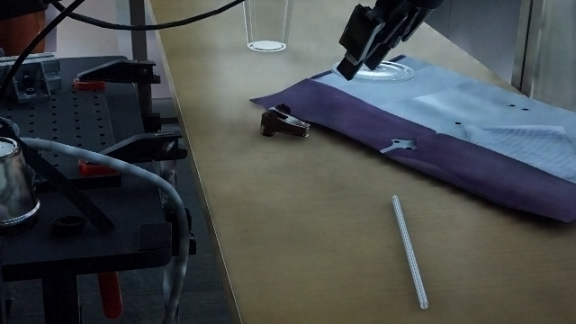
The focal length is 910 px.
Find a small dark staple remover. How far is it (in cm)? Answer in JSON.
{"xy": [281, 121], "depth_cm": 105.7}
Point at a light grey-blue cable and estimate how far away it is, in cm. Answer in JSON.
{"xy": [81, 152], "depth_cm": 87.7}
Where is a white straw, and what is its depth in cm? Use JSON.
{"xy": [419, 290], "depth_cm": 74.2}
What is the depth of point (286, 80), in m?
1.257
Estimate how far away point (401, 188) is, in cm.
93.9
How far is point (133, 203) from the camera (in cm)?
89.0
